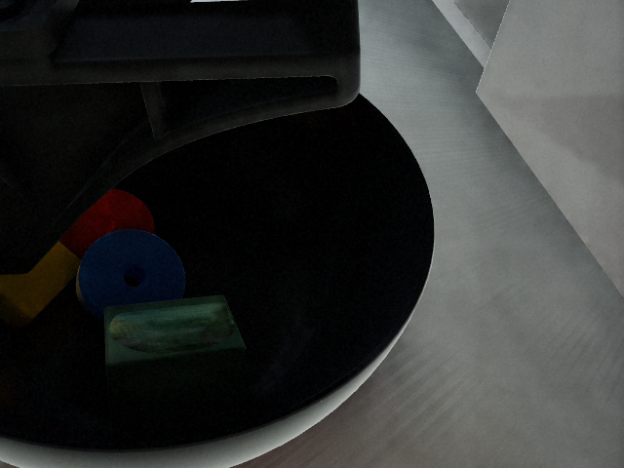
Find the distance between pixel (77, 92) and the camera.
14.1 cm.
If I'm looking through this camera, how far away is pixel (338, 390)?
17.0 cm.
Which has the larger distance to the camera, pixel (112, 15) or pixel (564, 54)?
Pixel (564, 54).
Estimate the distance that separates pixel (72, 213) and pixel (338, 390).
7.5 cm.
